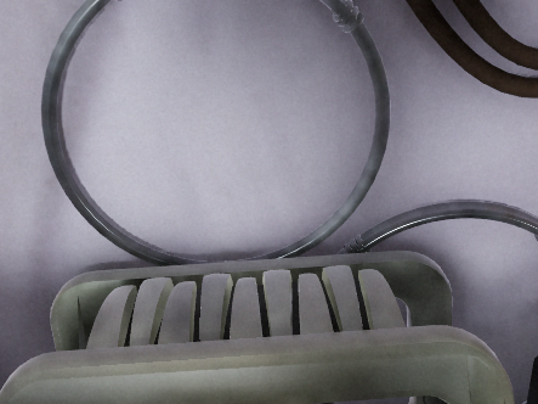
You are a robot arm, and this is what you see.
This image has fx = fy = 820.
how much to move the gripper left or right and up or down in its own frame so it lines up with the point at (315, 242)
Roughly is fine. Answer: 1 centimetre to the right, 2 centimetres up
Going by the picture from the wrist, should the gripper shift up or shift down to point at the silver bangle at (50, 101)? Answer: up
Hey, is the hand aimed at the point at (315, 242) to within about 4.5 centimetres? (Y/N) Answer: Y
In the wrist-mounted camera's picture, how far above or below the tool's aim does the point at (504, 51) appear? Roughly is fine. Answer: 5 centimetres up
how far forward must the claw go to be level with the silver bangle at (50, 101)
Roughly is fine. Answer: 1 centimetre
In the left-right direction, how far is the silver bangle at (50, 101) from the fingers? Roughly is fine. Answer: 3 centimetres to the left
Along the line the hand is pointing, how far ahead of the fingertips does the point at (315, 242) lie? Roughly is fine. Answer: 1 centimetre
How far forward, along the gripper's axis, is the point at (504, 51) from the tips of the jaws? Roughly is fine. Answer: 1 centimetre
